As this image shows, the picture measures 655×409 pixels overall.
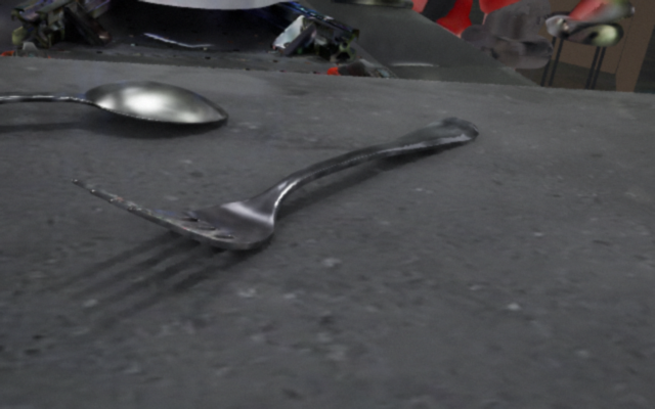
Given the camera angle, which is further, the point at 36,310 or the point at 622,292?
the point at 622,292

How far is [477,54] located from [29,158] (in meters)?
0.56

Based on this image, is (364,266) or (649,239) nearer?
(364,266)

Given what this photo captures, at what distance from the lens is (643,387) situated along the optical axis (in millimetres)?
168

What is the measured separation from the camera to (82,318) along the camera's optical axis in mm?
163

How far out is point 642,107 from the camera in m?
0.40

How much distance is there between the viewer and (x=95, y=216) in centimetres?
20.6

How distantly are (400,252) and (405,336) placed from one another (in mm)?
42

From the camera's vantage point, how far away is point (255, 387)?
0.493ft

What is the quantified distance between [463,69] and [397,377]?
1.787 ft

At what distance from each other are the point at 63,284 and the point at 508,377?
0.10 metres

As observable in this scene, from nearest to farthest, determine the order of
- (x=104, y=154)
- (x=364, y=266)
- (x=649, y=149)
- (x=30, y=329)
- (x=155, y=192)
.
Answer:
(x=30, y=329), (x=364, y=266), (x=155, y=192), (x=104, y=154), (x=649, y=149)

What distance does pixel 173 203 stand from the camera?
0.719ft

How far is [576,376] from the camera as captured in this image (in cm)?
16.8

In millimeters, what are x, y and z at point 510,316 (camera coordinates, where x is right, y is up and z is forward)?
(46, -28, 188)

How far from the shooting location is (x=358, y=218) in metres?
0.23

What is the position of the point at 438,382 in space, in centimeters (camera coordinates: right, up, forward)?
(2.4, -3.8, 15.9)

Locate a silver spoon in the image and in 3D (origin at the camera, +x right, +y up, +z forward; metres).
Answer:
[134,93], at (-0.068, 0.039, 0.264)

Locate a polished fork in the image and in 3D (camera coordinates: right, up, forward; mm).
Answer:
(241, 219), at (-24, -4, 210)
